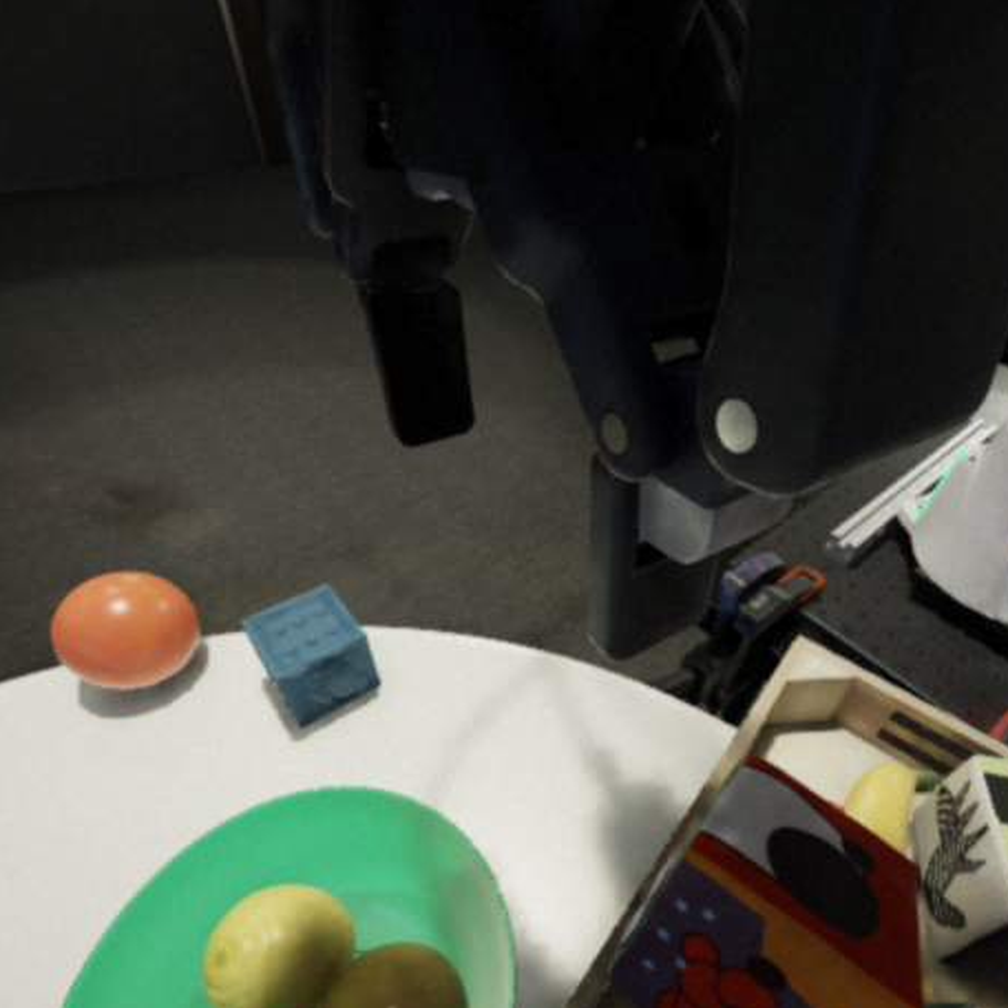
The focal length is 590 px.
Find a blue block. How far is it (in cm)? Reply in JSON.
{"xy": [326, 653], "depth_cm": 34.3}
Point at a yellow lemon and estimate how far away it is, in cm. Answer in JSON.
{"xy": [264, 947], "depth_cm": 23.2}
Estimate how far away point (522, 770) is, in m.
0.359
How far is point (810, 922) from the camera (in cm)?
17.8
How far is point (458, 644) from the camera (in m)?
0.422
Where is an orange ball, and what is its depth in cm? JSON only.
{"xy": [105, 646], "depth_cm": 33.5}
